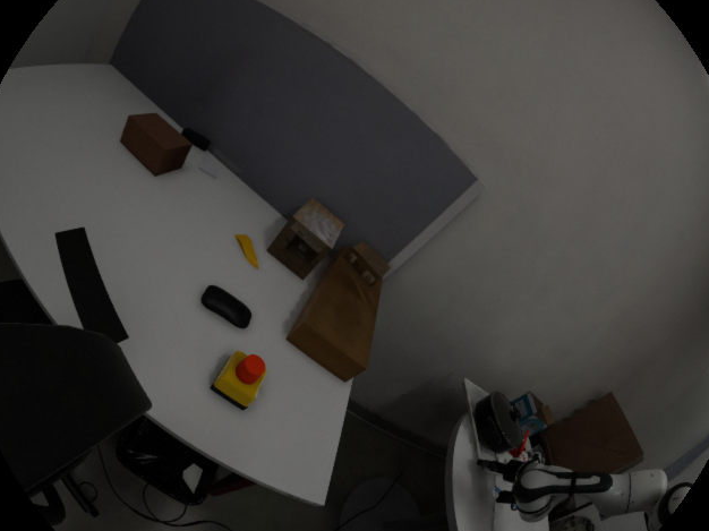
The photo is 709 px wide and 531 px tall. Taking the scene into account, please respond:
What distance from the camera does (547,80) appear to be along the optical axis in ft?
2.003

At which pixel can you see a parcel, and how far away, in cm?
(157, 146), 55.7 cm

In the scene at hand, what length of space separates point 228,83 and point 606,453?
8.383 ft

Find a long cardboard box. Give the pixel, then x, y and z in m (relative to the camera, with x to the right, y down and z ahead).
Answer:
(329, 335), at (-0.055, 0.152, 0.583)

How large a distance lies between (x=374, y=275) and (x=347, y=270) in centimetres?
8.7

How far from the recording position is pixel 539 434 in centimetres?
131.0

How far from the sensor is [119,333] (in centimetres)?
32.5

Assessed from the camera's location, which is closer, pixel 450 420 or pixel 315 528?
pixel 315 528

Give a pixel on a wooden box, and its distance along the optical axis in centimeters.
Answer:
(301, 243), 73.0 centimeters

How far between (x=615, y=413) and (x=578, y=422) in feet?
0.886

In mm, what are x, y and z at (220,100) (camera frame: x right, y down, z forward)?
(-478, -589, 781)

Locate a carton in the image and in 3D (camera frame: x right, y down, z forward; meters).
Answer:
(607,428), at (1.509, 0.972, 0.937)

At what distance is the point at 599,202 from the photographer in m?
0.728

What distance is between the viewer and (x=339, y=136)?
79.7 centimetres

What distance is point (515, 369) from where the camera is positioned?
3.690 ft

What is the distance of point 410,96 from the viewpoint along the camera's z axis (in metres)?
0.743

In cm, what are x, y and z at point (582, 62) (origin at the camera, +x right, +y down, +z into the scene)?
(79.1, -70.9, 53.4)

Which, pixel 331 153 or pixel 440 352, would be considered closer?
pixel 331 153

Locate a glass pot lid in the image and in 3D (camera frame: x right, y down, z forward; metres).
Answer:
(514, 436), at (0.583, 0.622, 0.752)

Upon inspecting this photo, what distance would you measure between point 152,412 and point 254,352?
0.245m

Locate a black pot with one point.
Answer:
(481, 421)

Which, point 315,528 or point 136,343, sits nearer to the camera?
point 136,343

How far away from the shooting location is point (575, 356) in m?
1.049
